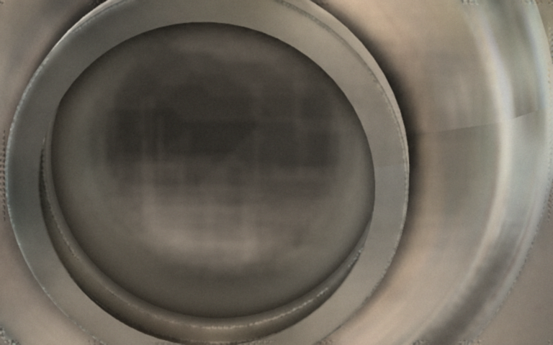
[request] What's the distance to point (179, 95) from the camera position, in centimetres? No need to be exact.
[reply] 11 cm.
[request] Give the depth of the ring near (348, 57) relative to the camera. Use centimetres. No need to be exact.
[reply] About 10 cm.
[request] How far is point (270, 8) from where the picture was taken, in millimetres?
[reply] The camera is 94 mm from point (270, 8).
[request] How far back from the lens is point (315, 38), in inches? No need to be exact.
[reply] Point (315, 38) sits about 4 in away.
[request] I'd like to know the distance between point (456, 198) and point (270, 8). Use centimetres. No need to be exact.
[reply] roughly 5 cm
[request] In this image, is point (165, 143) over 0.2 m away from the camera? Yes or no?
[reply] no
